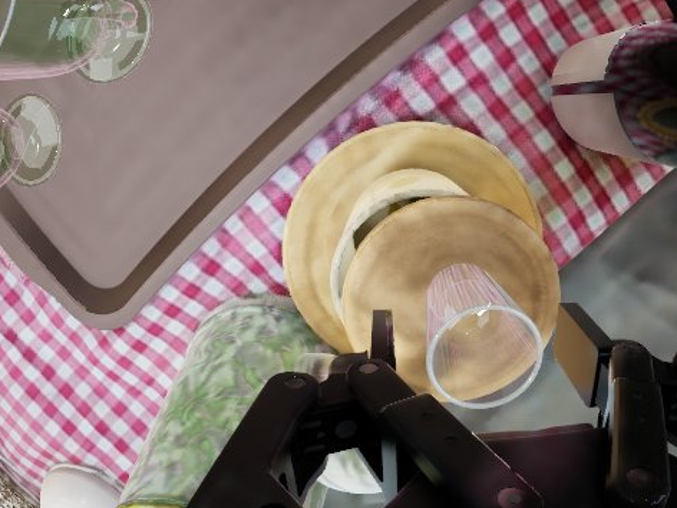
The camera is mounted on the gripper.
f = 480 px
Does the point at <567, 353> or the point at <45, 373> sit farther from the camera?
the point at <45, 373>
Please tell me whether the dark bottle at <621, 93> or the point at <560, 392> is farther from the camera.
the point at <560, 392>
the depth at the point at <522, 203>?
26.1 centimeters
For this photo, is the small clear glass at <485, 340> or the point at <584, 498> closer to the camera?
the point at <584, 498>
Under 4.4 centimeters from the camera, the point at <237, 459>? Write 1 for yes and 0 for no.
0
